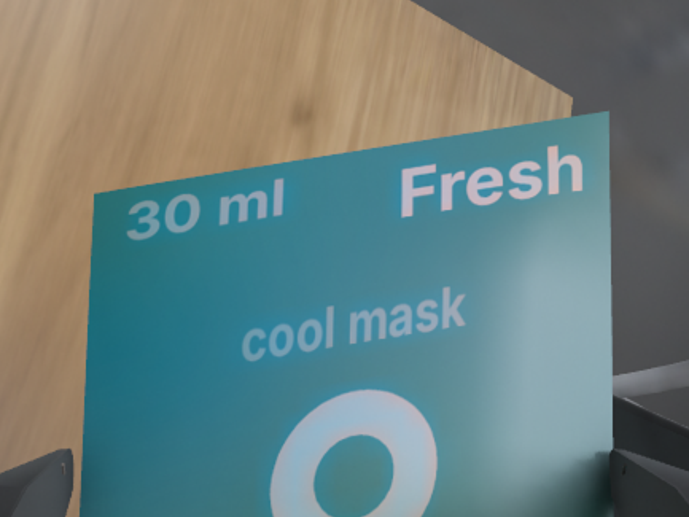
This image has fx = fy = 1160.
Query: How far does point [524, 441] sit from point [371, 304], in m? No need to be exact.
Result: 0.03 m
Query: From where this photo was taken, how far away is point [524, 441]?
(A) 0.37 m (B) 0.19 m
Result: B
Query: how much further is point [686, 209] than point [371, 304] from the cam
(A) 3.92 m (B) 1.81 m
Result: B
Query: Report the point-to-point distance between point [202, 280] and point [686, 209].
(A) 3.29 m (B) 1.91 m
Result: B
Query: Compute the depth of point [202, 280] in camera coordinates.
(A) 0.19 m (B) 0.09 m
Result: A
